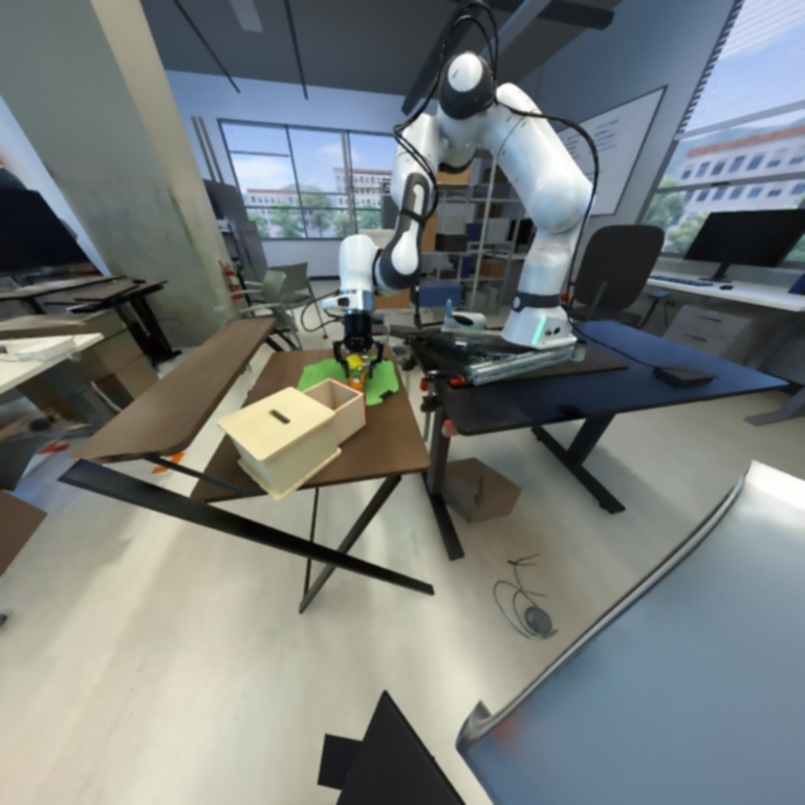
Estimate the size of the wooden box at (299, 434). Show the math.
Actual size: about 28.0 cm
Endpoints: (240, 465), (365, 401)
Size in pixels = sqrt((365 - 240)^2 + (465 - 401)^2) = 140 px
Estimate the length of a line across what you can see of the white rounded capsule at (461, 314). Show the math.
Actual size: about 14.8 cm
Endpoints: (446, 313), (485, 318)
Size in pixels = sqrt((485 - 446)^2 + (318 - 313)^2) = 39 px
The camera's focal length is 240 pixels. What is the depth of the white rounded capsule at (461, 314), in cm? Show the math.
Distance from the camera = focal length * actual size / size in pixels = 240 * 14.8 / 39 = 91.1 cm
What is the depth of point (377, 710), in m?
0.253
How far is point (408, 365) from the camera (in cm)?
89.9
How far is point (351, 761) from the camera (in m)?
0.232
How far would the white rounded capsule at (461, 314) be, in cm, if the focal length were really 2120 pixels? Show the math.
Distance from the camera = focal length * actual size / size in pixels = 2120 * 14.8 / 39 = 804.5 cm
